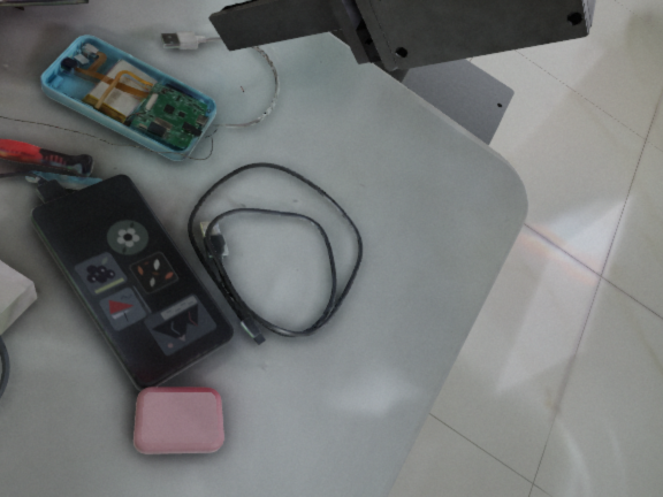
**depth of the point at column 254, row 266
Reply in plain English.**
The camera sees the point at column 254, row 266 at a depth of 452 mm.

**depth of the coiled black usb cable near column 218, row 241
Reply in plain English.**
The camera sees the coiled black usb cable near column 218, row 241 at a depth of 443 mm.

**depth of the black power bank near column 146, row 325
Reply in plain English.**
The camera sees the black power bank near column 146, row 325 at a depth of 393 mm.

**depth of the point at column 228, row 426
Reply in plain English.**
The camera sees the point at column 228, row 426 at a depth of 394 mm.

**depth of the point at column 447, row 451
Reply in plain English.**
The camera sees the point at column 447, row 451 at a depth of 1225 mm.

